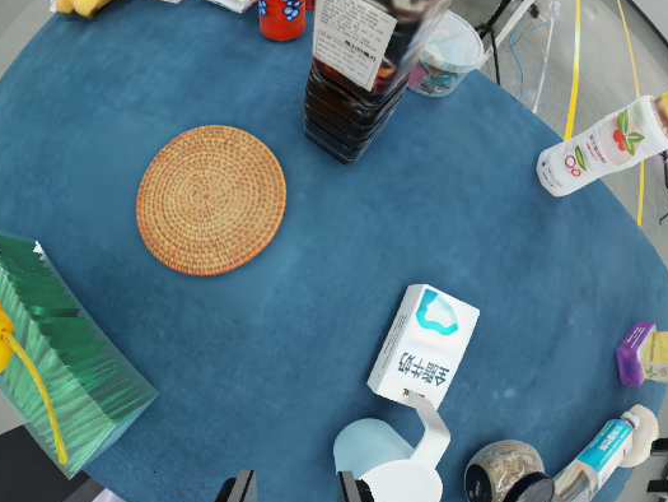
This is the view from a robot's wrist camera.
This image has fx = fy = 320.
**Question:** What's the depth of the white milk carton @ x=414, y=338 in this frame?
[1] 0.26 meters
[2] 0.12 meters
**Answer:** [1]

**Question:** The dark bottle @ x=388, y=10 from the spice jar @ x=489, y=484, distance?
[1] 0.39 meters
[2] 0.59 meters
**Answer:** [1]

**Question:** Determine whether the spice jar @ x=489, y=484 is positioned at a distance of less than 0.2 meters from the camera.
[1] Yes
[2] No
**Answer:** [2]

**Question:** Say whether the dark bottle @ x=388, y=10 sits closer to the lens than the white drink bottle @ x=589, y=161 does.
[1] Yes
[2] No
**Answer:** [1]

